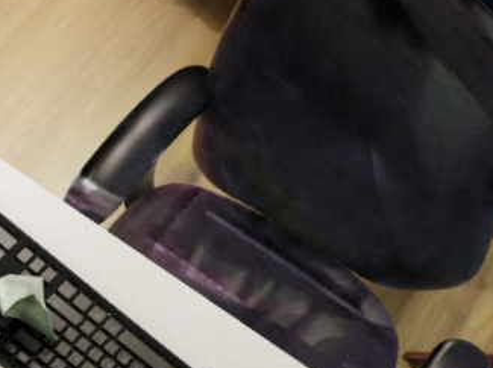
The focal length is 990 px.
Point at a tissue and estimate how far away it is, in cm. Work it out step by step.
Pixel: (20, 297)
Opposite edges: (1, 313), (45, 304)
Apparent size = sqrt((45 - 1)^2 + (313 - 304)^2) = 45 px
True size ≈ 5.1 cm
Distance = focal length * true size / apparent size = 990 * 5.1 / 45 = 112.2 cm
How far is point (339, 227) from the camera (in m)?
1.472
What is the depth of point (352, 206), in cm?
142.3
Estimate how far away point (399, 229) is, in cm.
140.0
